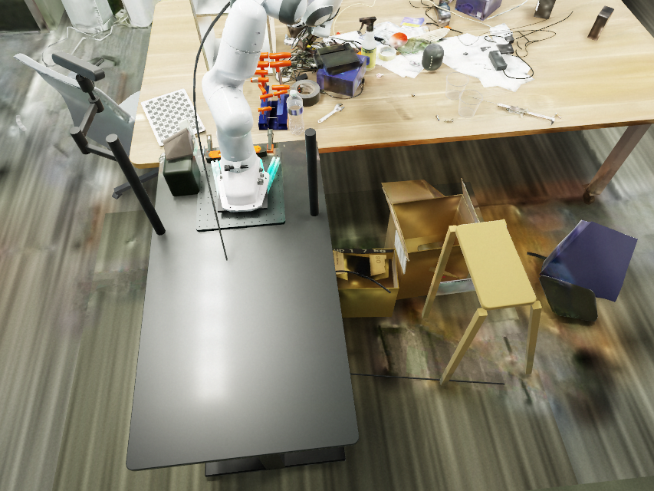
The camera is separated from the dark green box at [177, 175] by five feet.
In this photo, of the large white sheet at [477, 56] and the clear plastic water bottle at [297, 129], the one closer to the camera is the clear plastic water bottle.
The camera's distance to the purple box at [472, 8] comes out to eight feet.
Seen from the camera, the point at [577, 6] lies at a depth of eight feet.
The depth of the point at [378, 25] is eight feet.
